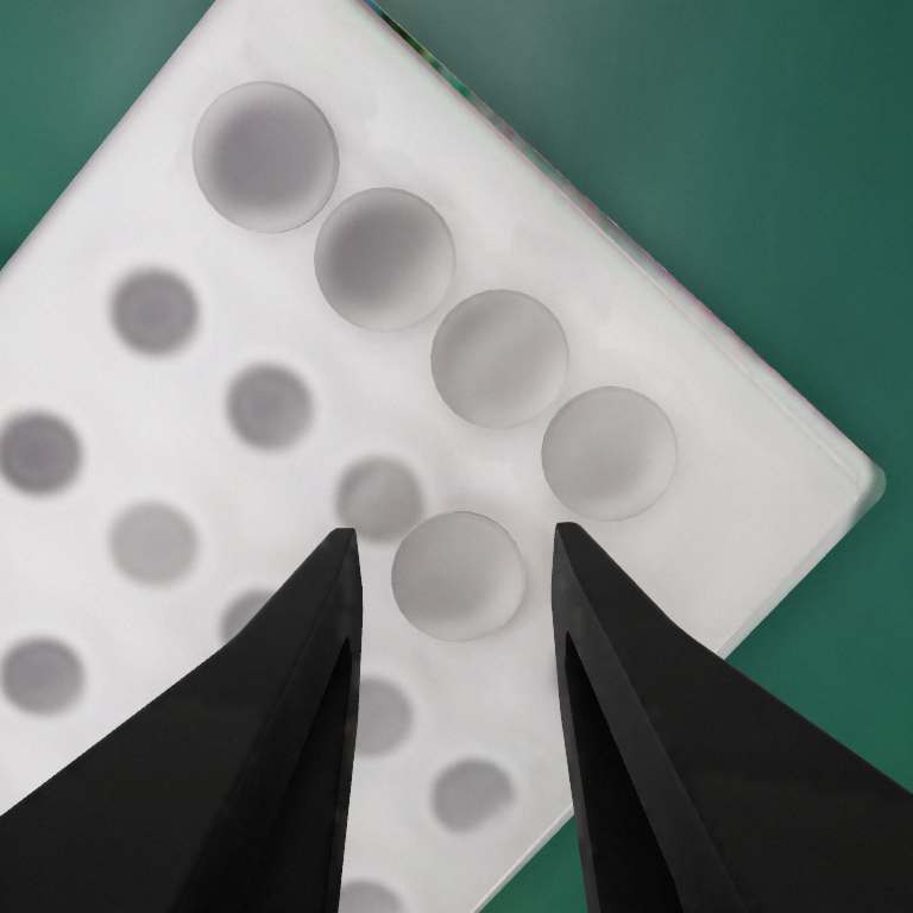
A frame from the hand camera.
Measured only along the gripper's pointing direction, how far away from the fingertips is the spot at <396, 228>? I need it in centimetres.
Answer:
The along-axis distance from the fingertips to the spot at <396, 228> works out to 2.6 centimetres.
How far am I from the spot at <327, 526>, measured at the fingertips? I need it in centimetres.
Answer:
The separation between the fingertips and the spot at <327, 526> measures 2.1 centimetres.
Ignoring left-right and up-down, how far ahead of the fingers along the tool axis is the spot at <133, 468>? I need it in centimetres.
Answer:
The forward distance from the fingertips along the approach axis to the spot at <133, 468> is 1.2 centimetres.
Which direction and how far sideways to align the fingertips with the spot at <396, 228>? I need it in centimetres.
Answer:
The TCP must translate sideways to align with the spot at <396, 228>, by 0.8 centimetres to the left.
